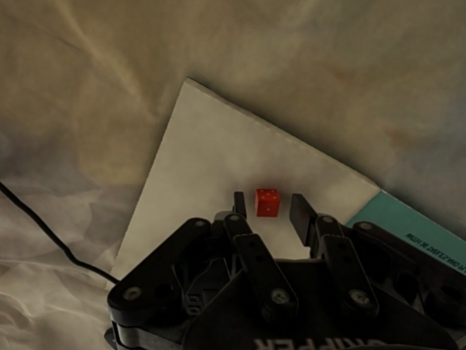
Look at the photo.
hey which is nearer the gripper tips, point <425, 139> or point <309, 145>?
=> Point <309, 145>.
